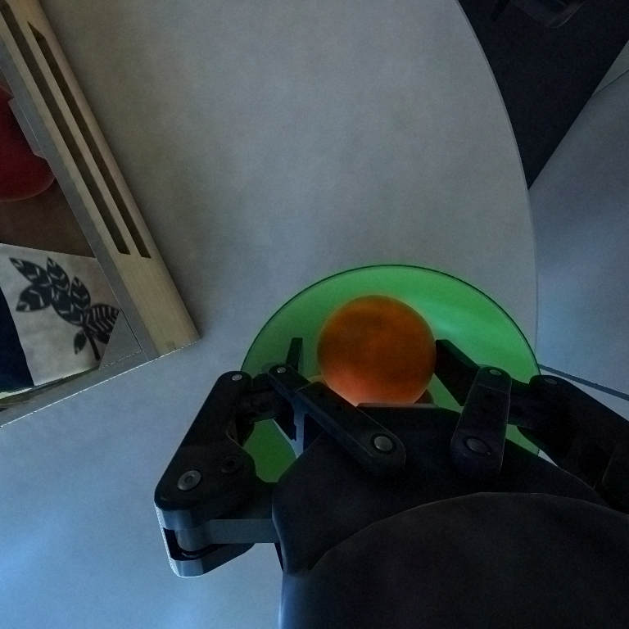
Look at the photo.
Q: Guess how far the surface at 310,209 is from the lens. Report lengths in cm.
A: 20cm from the camera.
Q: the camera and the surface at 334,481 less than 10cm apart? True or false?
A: True
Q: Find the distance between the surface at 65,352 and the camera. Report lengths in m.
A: 0.15m or so.
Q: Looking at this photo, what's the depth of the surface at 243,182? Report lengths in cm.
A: Maybe 20cm.
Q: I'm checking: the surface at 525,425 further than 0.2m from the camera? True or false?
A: False
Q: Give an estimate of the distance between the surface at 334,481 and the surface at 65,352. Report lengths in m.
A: They're about 0.17m apart.
